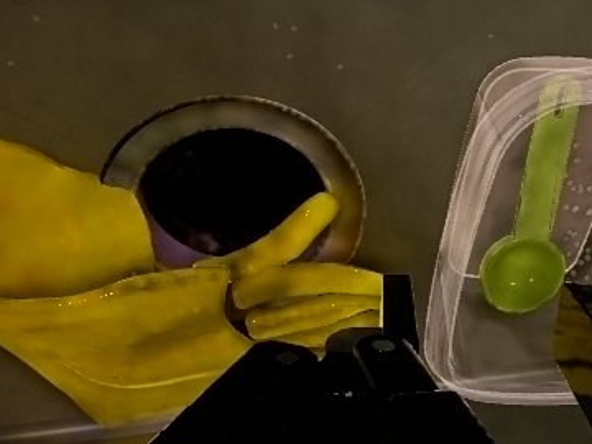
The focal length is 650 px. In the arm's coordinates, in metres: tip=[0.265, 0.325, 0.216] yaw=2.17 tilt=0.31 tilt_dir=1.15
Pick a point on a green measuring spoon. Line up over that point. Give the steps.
Green measuring spoon: at (540, 275)
Going straight down, the gripper lands at: (387, 104)
Error right in the picture ≈ 0.084 m
Error up in the picture ≈ -0.089 m
Picture right, in the arm's axes = (cos(yaw), sin(yaw)) = (cos(2.17), sin(2.17)) = (-0.564, 0.826)
Picture up, in the arm's axes = (-sin(yaw), cos(yaw)) = (-0.826, -0.564)
Move = error right × picture right + error up × picture up = 0.084 × (-0.564, 0.826) + (-0.089) × (-0.826, -0.564) = (0.026, 0.120) m
New position = tip + move = (0.265, 0.325) + (0.026, 0.120) = (0.291, 0.445) m
Distance to move = √(0.026² + 0.120²) = 0.123 m
Lined up before the move (within 0.02 m)? 0.123 ≥ 0.02, so no
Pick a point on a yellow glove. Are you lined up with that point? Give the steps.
Yellow glove: at (94, 336)
Going straight down, the gripper lands at: (387, 104)
Error right in the picture ≈ -0.136 m
Error up in the picture ≈ -0.105 m
Picture right, in the arm's axes = (cos(yaw), sin(yaw)) = (cos(2.17), sin(2.17)) = (-0.564, 0.826)
Picture up, in the arm's axes = (-sin(yaw), cos(yaw)) = (-0.826, -0.564)
Move = error right × picture right + error up × picture up = -0.136 × (-0.564, 0.826) + (-0.105) × (-0.826, -0.564) = (0.163, -0.053) m
New position = tip + move = (0.265, 0.325) + (0.163, -0.053) = (0.428, 0.272) m
Distance to move = √(0.163² + (-0.053)²) = 0.171 m
Lined up (within 0.02 m)? 0.171 ≥ 0.02, so no
